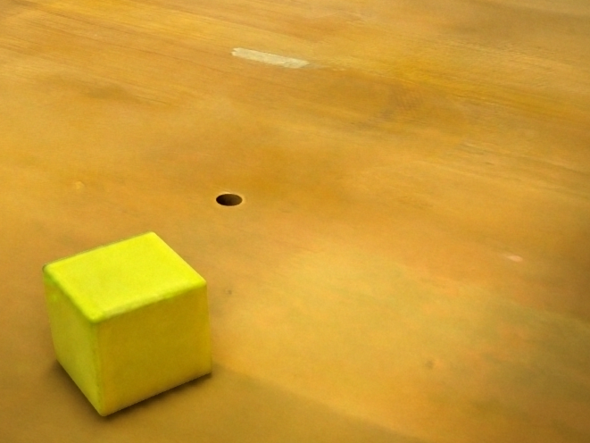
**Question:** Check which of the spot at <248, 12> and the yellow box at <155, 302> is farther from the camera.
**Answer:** spot at <248, 12>

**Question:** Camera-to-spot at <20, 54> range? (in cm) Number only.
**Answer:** 48.0

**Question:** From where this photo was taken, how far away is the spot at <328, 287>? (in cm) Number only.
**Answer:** 30.7

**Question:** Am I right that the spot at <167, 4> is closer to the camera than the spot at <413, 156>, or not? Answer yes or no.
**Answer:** no

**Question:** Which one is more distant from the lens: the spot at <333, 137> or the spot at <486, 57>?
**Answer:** spot at <486, 57>

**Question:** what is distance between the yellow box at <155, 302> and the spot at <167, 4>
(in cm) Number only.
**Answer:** 35.4

